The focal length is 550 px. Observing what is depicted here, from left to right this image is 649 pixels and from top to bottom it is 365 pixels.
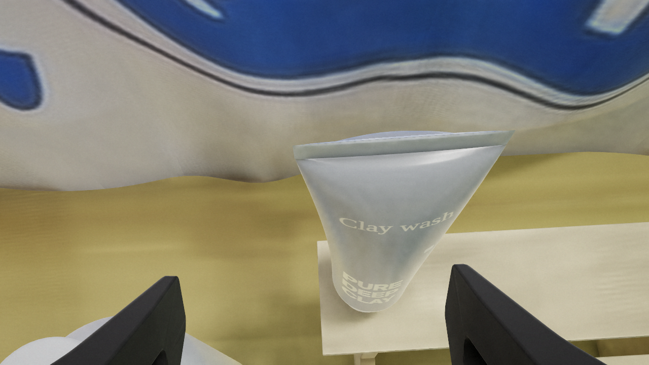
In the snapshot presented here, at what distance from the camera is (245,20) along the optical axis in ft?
0.705

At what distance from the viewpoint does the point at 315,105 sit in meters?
0.280

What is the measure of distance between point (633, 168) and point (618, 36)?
0.680ft

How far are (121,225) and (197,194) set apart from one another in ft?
0.181

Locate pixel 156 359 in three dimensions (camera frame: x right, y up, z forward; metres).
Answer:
(-0.032, -0.033, 0.103)

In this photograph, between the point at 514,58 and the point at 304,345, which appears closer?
the point at 514,58

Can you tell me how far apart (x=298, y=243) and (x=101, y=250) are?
133 millimetres

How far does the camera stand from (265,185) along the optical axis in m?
0.386

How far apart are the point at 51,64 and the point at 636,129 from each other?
350 millimetres

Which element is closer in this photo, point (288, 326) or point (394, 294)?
point (394, 294)

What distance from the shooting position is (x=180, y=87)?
0.288 meters

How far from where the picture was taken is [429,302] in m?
0.235

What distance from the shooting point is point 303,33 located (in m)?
0.224

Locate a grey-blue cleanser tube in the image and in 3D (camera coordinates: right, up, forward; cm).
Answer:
(396, 176), at (1.5, 0.1, 11.6)

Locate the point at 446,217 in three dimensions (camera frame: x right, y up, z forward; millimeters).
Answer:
(29, -8, 129)

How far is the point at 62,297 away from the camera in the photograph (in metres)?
0.357

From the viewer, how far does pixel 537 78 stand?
24.7cm

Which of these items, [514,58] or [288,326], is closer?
[514,58]
